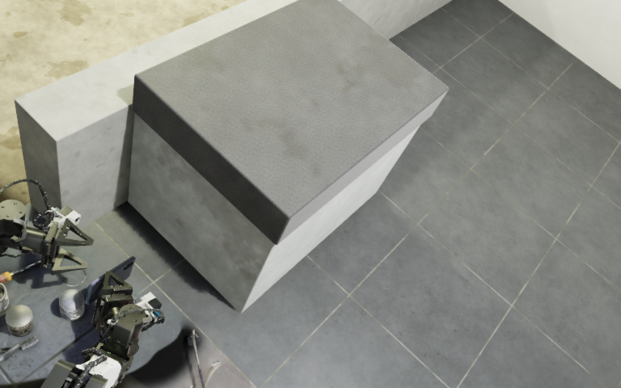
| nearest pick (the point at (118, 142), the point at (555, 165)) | point at (118, 142) |
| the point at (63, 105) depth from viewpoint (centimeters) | 130 |
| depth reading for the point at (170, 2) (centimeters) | 250 |
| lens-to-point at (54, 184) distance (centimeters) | 138 |
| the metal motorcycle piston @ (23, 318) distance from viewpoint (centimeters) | 135 |
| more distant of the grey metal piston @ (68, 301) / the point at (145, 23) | point at (145, 23) |
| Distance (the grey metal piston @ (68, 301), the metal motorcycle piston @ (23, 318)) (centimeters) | 10 |
